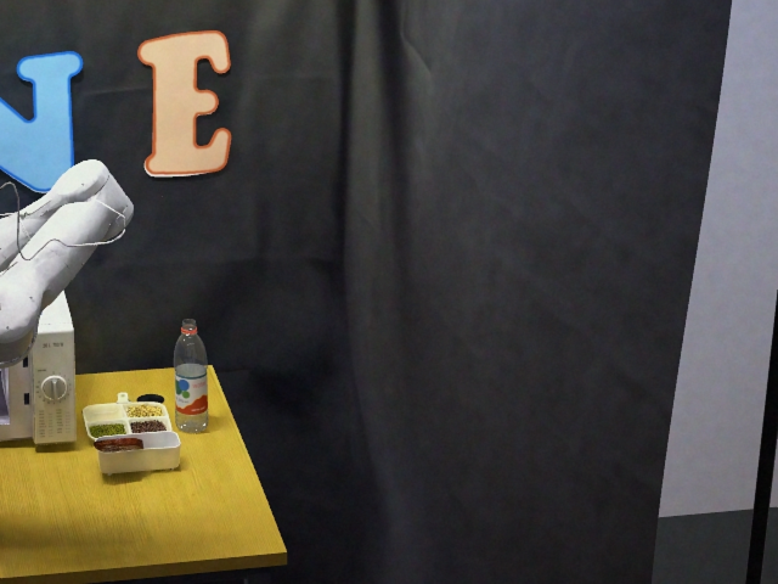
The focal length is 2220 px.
The real-world width of the clear water bottle is close to 0.06 metres.
The maximum extent of the clear water bottle is roughly 0.22 metres.
Along the camera's viewing axis, the white rectangular dish is 4.20 metres out.
